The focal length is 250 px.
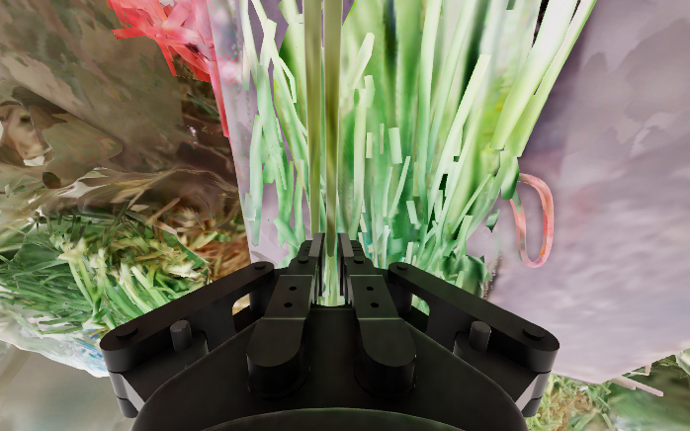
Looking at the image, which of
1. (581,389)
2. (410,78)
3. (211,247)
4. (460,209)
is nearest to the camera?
(410,78)

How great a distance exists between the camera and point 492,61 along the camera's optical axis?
0.125 metres

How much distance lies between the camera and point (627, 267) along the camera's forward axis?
0.668 ft

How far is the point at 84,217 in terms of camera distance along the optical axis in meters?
0.428

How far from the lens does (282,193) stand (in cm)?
19.9

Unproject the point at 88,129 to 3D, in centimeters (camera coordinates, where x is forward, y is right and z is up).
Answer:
(50.8, -53.6, 17.8)

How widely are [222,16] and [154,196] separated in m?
0.360

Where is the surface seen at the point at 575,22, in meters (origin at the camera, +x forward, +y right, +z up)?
(0.108, 0.091, 0.077)

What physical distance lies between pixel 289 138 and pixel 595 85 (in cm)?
17.0

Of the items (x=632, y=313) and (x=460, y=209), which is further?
(x=632, y=313)

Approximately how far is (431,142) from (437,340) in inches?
3.99

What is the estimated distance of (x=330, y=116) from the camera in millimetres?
103

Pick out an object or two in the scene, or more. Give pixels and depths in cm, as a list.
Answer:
- red tie (545, 195): 17.3 cm
- crumpled brown sheet (94, 146): 49.1 cm

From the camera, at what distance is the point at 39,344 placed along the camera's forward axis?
493mm

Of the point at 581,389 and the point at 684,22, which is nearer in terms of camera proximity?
the point at 684,22

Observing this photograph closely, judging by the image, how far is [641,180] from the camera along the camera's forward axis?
0.163 metres

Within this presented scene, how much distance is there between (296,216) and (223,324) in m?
0.131

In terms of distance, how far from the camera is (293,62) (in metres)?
0.141
